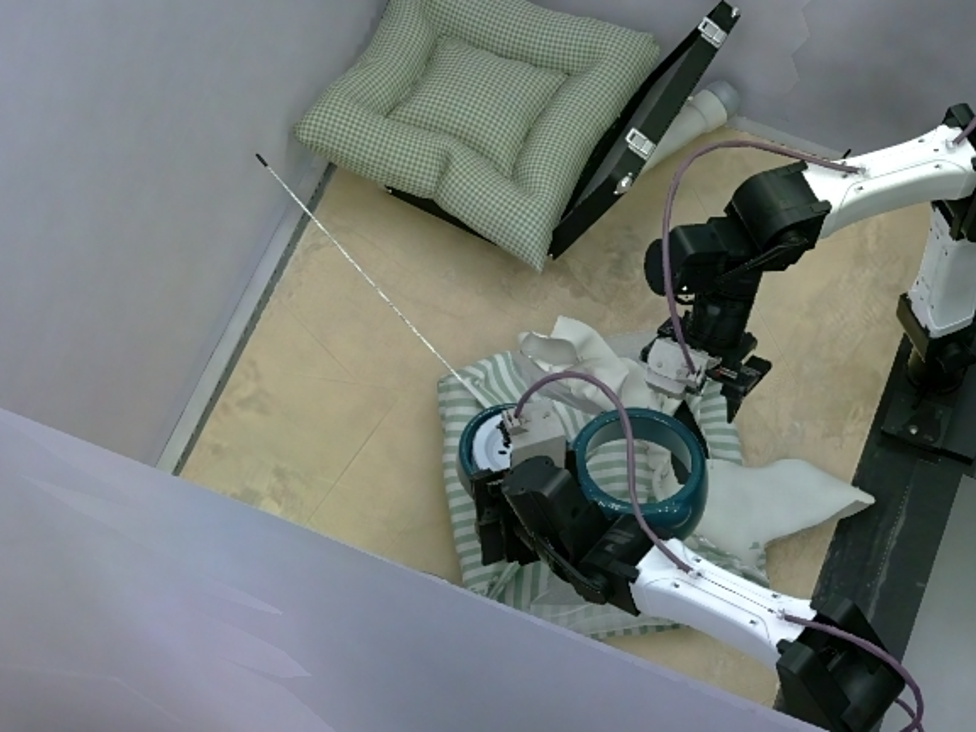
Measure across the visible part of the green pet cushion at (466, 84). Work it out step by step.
Real size ~ 29.9 cm
Edge pixels: (374, 36), (592, 152)
Apparent size = sqrt((592 - 374)**2 + (152 - 36)**2) = 247 px
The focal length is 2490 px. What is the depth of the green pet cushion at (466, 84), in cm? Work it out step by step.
Distance = focal length * real size / apparent size = 2490 * 29.9 / 247 = 301.4 cm
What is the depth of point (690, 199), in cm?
300.3
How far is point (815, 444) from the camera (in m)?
2.829
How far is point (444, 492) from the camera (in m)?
2.774
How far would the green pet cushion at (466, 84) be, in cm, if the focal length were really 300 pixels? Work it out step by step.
Distance = focal length * real size / apparent size = 300 * 29.9 / 247 = 36.3 cm
